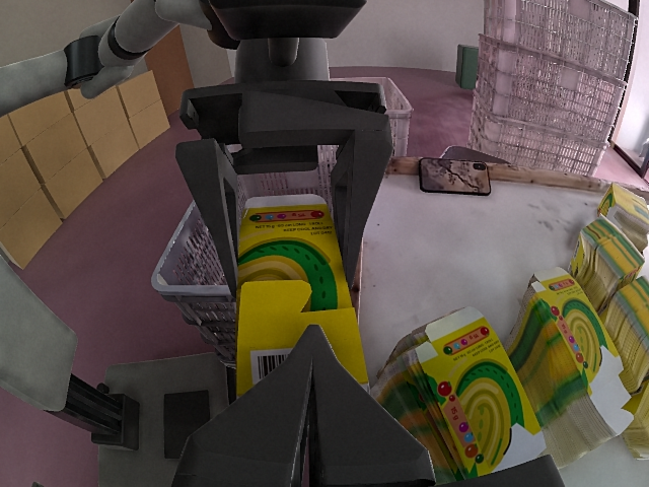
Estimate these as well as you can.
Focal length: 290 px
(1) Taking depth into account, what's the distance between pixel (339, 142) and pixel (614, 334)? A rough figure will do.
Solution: The segment joining pixel (339, 142) and pixel (614, 334) has a length of 14 inches.
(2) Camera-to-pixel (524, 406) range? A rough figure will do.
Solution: Along the camera's viewing axis, pixel (524, 406) is 6 inches out.
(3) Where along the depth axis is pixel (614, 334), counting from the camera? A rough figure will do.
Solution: From the lens, pixel (614, 334) is about 8 inches away.
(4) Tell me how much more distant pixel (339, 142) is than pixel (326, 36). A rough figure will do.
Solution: How much farther pixel (339, 142) is than pixel (326, 36) from the camera: 2 inches.
